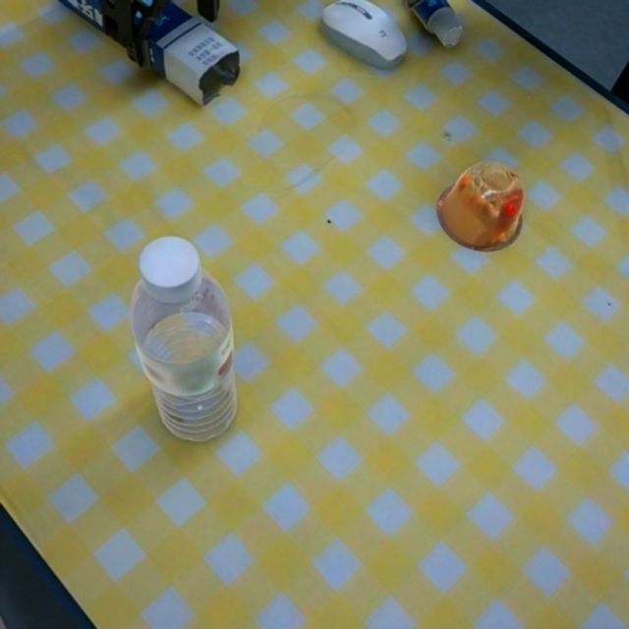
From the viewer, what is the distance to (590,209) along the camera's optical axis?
729 mm

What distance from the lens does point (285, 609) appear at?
52.9 cm

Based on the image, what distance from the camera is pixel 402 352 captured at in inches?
25.06

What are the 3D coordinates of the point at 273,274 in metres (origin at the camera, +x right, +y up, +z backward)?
(-0.036, 0.035, -0.661)

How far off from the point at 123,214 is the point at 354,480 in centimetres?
31.3

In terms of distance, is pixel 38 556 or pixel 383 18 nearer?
pixel 38 556

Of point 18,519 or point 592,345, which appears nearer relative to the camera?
point 18,519

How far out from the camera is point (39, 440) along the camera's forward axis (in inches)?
22.41

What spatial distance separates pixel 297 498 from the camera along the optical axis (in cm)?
56.8

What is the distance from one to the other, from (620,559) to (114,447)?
1.293 feet

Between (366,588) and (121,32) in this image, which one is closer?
(366,588)

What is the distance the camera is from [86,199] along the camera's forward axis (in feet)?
2.229

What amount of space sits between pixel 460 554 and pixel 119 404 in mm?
285

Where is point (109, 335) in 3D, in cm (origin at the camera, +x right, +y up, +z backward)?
(-16.9, -1.7, -61.7)

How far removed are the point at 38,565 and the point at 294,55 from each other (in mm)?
548

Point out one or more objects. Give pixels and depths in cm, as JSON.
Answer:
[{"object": "clear plastic bottle", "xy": [200, 408], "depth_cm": 51.8}, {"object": "orange jelly cup", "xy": [487, 205], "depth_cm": 66.0}, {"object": "white computer mouse", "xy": [366, 26], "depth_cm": 77.5}]

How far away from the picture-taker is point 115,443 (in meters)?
0.574

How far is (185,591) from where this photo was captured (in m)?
0.528
